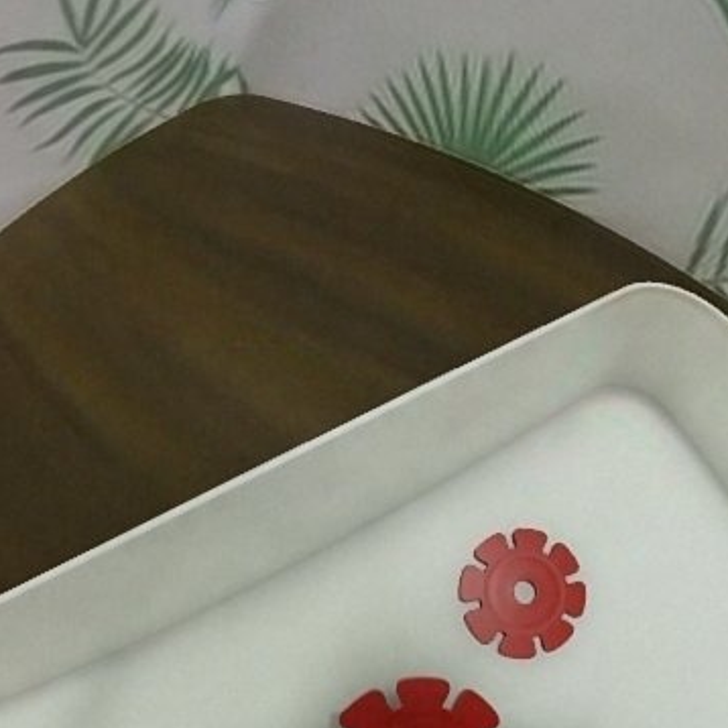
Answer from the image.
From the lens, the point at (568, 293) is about 169 mm away.
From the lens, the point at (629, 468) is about 126 mm away.
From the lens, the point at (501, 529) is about 116 mm away.
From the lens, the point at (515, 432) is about 126 mm away.
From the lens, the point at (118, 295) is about 165 mm away.
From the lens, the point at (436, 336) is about 155 mm away.
